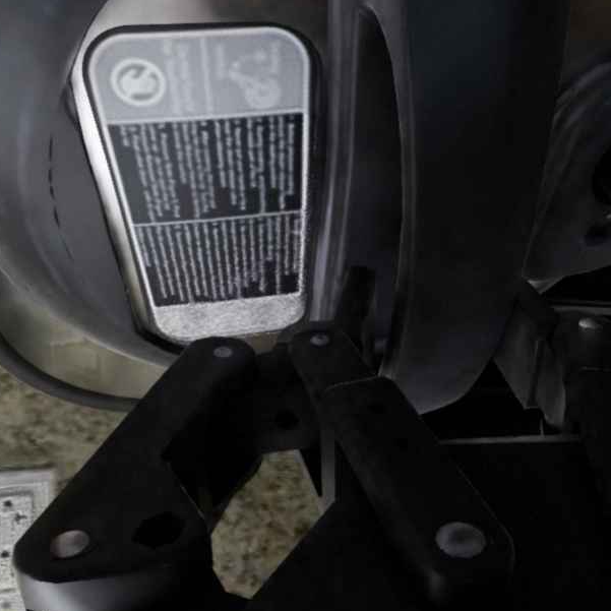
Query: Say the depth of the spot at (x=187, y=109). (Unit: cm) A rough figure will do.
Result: 15 cm
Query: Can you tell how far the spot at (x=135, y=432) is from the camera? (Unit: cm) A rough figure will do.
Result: 10 cm
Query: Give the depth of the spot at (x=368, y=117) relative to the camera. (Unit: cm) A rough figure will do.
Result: 14 cm
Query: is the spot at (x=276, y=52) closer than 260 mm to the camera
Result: yes
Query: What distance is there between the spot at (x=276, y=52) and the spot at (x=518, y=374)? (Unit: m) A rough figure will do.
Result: 0.09 m
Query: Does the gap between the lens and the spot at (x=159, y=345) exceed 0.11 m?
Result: yes
